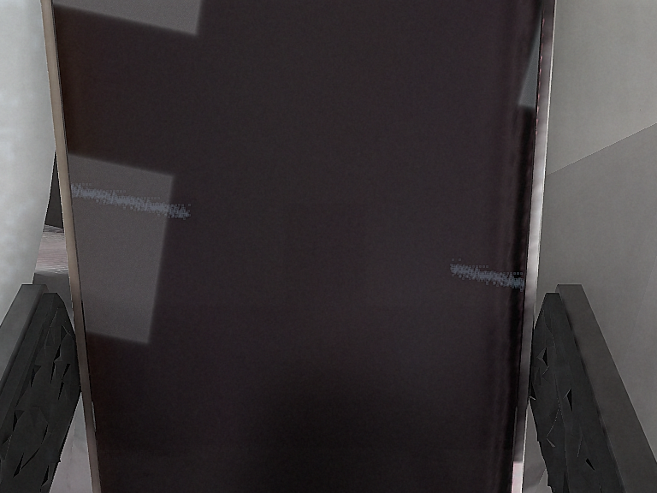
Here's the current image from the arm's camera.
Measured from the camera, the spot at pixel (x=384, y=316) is 5 inches away.
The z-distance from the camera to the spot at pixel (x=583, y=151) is 7 inches.
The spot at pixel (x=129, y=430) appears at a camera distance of 5 inches.
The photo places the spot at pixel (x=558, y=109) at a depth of 6 inches.
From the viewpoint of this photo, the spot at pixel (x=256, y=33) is 4 inches away.
